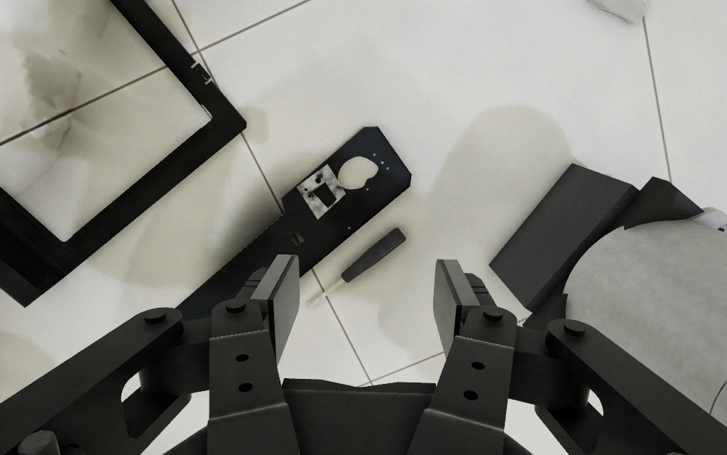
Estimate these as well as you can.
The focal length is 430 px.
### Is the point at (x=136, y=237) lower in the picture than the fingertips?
No.

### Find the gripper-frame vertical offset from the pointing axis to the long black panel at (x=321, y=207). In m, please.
For the arm to point straight at the long black panel at (x=321, y=207), its up/down shift in the tool frame is 0.051 meters down.

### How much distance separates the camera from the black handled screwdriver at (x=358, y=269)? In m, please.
0.462 meters from the camera.

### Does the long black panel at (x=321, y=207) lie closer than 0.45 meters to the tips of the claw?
Yes

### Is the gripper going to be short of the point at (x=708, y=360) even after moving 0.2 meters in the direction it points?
No

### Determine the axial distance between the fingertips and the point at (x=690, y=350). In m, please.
Roughly 0.102 meters ahead of the tips.

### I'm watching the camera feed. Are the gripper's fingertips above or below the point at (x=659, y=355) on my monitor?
In the image, the gripper's fingertips are above the point at (x=659, y=355).

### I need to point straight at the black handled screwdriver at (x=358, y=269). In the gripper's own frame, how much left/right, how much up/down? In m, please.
To line the gripper up with the black handled screwdriver at (x=358, y=269) in its own frame, it should move 0.014 meters left and 0.118 meters down.

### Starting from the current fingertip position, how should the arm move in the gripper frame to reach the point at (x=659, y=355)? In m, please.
I'd say 0.195 meters right, 0.105 meters down and 0.118 meters forward.

